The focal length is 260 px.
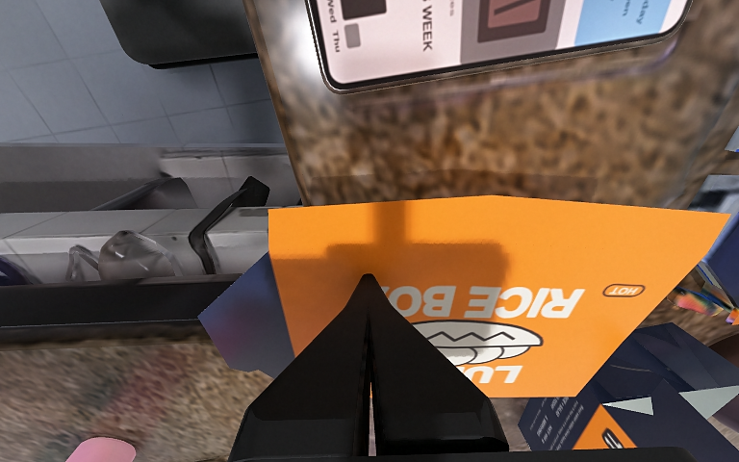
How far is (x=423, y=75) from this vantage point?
123 millimetres

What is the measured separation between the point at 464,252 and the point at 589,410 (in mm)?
213

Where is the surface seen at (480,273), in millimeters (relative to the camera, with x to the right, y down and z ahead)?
(49, 19, 114)

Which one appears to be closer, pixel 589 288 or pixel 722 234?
pixel 589 288

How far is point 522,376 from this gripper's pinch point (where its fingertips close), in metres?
0.118

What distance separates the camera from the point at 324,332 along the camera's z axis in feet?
0.220

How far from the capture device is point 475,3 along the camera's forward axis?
110mm

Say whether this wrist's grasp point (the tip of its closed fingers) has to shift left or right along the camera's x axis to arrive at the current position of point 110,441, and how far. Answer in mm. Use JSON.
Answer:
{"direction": "left", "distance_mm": 304}

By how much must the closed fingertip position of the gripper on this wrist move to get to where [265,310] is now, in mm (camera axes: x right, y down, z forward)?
(-52, 15, 10)

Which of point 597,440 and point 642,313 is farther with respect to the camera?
point 597,440

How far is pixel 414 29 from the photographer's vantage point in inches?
4.47

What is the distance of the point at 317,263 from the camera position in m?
0.111

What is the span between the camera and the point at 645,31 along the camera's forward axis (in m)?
0.117

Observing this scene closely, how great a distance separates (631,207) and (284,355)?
0.176 m

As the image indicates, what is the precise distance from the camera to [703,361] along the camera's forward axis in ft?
0.668

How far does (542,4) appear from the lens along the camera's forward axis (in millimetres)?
111

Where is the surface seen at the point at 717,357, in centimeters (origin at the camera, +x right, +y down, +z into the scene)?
(27.7, 10.1, 20.5)

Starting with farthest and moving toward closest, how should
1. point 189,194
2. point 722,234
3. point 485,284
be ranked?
point 189,194 > point 722,234 > point 485,284

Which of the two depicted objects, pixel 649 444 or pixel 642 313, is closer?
pixel 642 313

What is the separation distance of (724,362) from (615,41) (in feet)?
0.866

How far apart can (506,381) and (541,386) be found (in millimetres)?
25

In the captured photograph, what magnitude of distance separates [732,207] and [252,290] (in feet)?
0.919

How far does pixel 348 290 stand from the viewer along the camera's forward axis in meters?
0.119

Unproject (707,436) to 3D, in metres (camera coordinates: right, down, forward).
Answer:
(0.172, 0.104, 0.131)

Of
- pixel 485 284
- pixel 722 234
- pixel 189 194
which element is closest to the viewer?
pixel 485 284

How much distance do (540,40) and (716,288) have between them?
25.7 centimetres

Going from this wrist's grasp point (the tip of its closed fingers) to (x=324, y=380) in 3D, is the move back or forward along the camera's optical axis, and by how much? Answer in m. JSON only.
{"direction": "back", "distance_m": 0.069}
